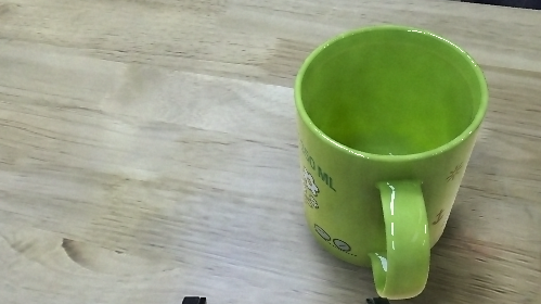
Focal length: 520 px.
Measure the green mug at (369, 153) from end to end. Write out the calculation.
True size: about 12.2 cm
Endpoints: (334, 254), (414, 28)
Size in the image = sqrt((414 - 334)^2 + (254 - 28)^2) = 240 px
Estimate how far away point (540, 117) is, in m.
0.338
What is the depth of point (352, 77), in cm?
27.4
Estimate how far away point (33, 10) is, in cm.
44.9
